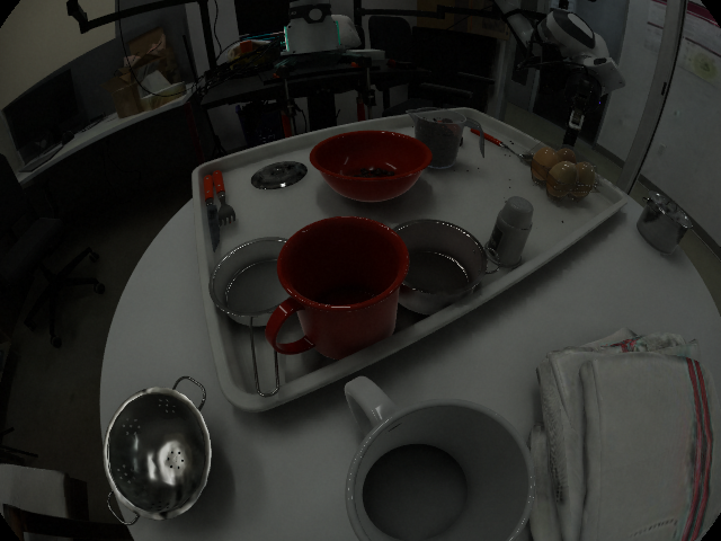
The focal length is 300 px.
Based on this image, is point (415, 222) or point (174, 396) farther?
point (415, 222)

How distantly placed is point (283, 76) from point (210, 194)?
342 mm

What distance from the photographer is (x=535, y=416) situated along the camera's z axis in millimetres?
194

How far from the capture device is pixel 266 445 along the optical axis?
190mm

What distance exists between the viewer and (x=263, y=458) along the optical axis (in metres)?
0.18

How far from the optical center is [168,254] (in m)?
0.34

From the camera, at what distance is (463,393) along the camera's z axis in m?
0.22

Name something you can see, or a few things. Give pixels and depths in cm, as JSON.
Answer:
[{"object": "red bowl", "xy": [411, 158], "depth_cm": 41.2}, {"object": "steel colander", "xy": [171, 434], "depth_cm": 18.1}, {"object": "small grey shaker", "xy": [506, 237], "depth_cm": 27.8}, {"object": "white mug", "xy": [423, 479], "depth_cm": 16.7}, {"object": "red mug", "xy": [331, 266], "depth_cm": 26.2}, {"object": "steel pot", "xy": [660, 228], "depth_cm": 30.1}]

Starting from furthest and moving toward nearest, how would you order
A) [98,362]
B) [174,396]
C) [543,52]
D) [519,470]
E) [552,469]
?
[98,362]
[543,52]
[174,396]
[552,469]
[519,470]

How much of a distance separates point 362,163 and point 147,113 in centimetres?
137.8

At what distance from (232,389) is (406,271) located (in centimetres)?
14.8

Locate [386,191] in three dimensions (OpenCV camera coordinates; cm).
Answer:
(3.1, -9.4, 34.6)

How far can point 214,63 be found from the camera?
81.6 centimetres

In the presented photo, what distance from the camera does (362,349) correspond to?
214 mm

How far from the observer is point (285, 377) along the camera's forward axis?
226 mm

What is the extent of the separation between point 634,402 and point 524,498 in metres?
0.11

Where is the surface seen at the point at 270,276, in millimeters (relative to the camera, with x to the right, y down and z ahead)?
(-92, 6, 298)
